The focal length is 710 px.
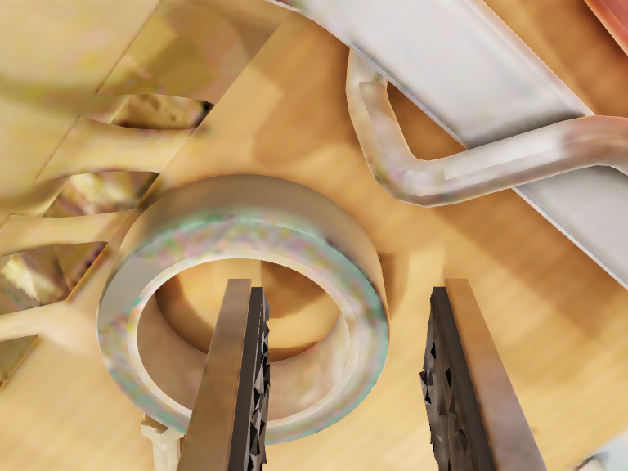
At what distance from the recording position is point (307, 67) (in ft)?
0.38

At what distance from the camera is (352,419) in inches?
6.20

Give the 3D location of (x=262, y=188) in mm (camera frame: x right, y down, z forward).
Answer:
(-9, -8, 120)

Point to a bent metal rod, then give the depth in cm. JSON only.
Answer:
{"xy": [534, 149], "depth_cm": 8.7}

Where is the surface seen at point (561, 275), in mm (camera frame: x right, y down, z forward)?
(48, 8, 138)

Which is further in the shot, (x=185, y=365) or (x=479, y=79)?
(x=185, y=365)

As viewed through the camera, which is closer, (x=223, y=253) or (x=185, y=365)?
(x=223, y=253)

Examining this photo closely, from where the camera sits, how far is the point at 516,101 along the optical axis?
0.299 ft

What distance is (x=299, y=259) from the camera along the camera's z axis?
4.53 inches

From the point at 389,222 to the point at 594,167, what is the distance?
0.141 ft

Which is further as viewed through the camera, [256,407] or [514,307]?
[514,307]

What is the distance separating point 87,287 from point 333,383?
0.05 m

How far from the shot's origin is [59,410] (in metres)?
0.15

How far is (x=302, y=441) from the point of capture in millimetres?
161

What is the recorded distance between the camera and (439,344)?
111 mm

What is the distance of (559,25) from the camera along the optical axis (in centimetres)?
11.3

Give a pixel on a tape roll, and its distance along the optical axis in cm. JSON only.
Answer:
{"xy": [283, 207], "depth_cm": 11.6}

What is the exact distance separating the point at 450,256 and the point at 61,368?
0.273 ft
